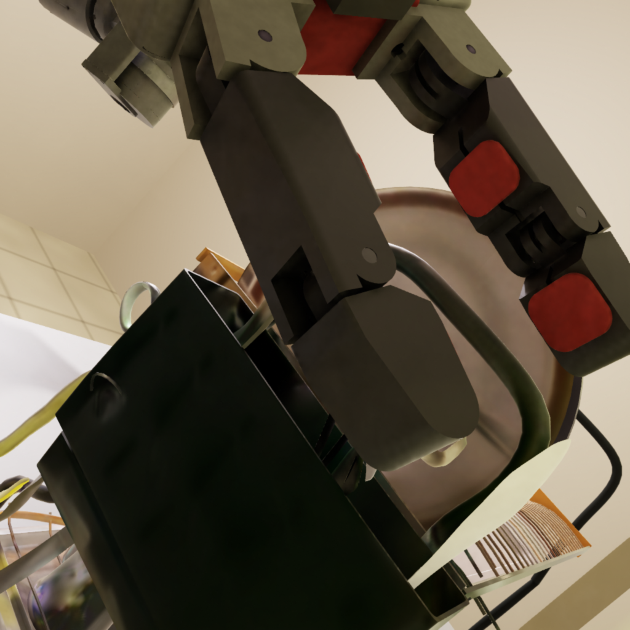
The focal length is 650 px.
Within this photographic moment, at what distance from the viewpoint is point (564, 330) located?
0.954ft

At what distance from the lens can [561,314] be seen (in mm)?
290

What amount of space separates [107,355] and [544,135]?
10.21 inches

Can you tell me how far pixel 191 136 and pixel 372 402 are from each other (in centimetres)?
12.7

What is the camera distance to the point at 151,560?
32.6 centimetres

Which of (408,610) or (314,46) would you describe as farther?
(314,46)

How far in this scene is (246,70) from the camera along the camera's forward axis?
0.745 ft

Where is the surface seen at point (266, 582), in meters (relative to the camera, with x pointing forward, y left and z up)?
(0.296, 0.022, -0.121)

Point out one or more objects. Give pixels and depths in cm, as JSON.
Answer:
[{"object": "white rice paddle", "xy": [510, 491], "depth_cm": 24.8}]

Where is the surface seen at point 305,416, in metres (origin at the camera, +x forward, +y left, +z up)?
(0.362, 0.005, -0.056)

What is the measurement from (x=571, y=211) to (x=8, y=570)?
0.38 meters

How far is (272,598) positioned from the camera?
11.54 inches

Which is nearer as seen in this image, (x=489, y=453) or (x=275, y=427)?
(x=275, y=427)

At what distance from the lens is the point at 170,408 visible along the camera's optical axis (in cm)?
34.1

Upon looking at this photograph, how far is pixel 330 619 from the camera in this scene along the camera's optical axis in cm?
27.9

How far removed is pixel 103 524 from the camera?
362mm

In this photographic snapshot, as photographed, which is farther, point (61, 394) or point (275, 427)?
point (61, 394)

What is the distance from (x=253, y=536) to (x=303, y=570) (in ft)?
0.10
